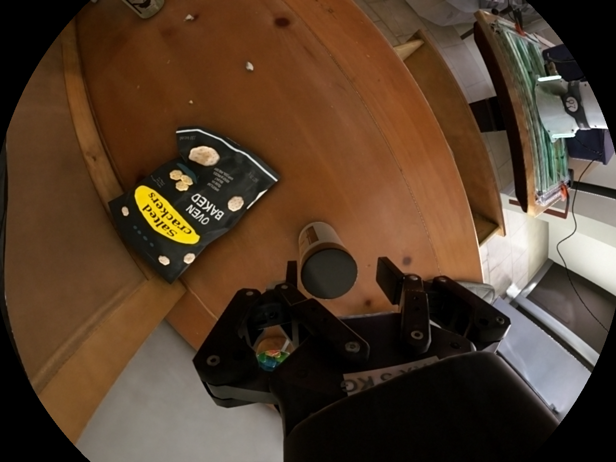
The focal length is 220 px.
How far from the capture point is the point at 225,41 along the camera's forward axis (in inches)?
7.01

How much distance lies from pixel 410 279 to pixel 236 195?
17.4 centimetres

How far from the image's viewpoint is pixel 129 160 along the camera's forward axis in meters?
0.207

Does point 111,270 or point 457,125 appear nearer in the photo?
point 111,270

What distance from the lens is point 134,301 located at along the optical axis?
170 millimetres

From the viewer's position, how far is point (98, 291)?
136 mm

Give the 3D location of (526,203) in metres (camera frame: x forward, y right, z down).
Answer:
(0.405, 0.637, -0.081)

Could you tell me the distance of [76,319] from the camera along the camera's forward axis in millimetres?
100

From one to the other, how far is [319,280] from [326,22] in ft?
0.955

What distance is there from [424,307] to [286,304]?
6.4 centimetres

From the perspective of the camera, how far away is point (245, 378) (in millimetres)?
64

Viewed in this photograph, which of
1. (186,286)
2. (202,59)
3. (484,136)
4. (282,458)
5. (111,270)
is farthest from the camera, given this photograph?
(484,136)

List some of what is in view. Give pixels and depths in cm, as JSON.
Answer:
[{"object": "black snack bag", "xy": [213, 204], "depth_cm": 19.7}, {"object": "spice bottle", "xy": [307, 240], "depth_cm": 19.5}]

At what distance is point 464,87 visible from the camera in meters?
0.956

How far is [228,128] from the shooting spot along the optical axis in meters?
0.210

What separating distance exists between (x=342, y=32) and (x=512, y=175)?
1.823 metres

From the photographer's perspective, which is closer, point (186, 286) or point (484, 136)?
point (186, 286)

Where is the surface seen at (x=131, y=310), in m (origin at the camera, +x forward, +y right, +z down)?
(0.161, -0.180, 0.081)
